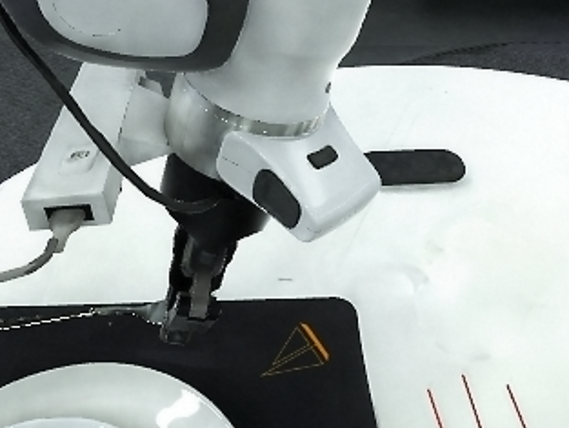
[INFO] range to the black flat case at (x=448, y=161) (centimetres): 68.1
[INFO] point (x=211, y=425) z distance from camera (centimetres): 45.2
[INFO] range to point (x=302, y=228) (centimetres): 32.5
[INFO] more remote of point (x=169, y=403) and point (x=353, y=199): point (x=169, y=403)
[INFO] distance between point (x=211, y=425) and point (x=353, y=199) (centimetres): 20.3
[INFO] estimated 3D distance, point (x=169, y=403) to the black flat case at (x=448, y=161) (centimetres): 38.3
